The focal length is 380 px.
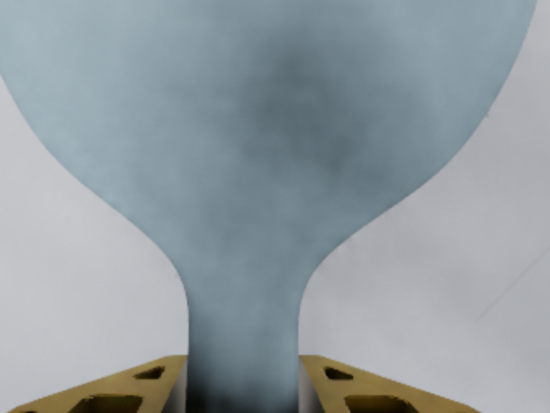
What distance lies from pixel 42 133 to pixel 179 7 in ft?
0.087

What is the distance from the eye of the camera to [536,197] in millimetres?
151

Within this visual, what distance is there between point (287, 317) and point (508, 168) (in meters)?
0.124

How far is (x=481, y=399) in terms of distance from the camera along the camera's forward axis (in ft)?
0.532

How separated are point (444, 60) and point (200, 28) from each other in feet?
0.090

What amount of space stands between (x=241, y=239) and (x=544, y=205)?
0.467 feet

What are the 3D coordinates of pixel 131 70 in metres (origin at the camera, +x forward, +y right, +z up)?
(0.042, -0.017, 0.016)

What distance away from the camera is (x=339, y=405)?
6.5 cm

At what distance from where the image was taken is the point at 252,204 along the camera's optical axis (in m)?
0.051

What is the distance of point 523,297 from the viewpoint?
15.7cm

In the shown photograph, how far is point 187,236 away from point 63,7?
0.104 feet

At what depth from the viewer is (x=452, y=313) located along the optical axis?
157mm

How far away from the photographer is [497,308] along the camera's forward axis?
15.7 centimetres

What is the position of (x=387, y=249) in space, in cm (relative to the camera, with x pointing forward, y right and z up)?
(15.3, 4.1, -1.7)

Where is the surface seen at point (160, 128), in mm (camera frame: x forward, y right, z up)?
(45, -15, 10)

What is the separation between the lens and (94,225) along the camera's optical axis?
5.82 inches

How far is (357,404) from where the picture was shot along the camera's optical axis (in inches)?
2.75

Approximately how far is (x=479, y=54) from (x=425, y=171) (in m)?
0.015
